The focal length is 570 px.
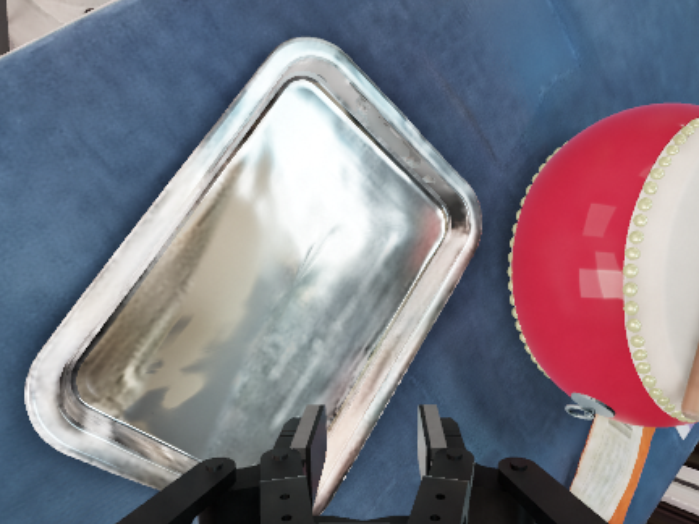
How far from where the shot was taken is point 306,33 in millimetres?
338

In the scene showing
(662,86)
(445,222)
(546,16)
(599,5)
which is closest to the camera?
(445,222)

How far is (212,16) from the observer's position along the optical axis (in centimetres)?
31.2

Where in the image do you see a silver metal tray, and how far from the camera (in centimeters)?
(243, 290), 32.3 centimeters

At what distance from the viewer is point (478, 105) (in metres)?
0.40

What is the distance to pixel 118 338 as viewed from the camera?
293 millimetres

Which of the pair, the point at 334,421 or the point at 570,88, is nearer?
the point at 334,421

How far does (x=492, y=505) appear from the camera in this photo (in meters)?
0.16

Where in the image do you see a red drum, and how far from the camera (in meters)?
(591, 257), 0.334 meters

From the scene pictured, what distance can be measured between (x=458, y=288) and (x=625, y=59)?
26.3cm

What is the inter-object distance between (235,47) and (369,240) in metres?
0.13

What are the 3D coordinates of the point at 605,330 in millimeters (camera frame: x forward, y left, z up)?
(334, -157, -42)

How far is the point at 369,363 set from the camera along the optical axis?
14.33 inches

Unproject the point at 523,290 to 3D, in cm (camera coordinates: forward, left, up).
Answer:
(38.2, -12.0, -2.0)

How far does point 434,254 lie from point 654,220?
138mm

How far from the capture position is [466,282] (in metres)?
0.40

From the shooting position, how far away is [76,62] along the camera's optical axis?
0.28 meters

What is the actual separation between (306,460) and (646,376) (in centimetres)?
25.2

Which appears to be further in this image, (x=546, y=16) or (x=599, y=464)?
(x=599, y=464)
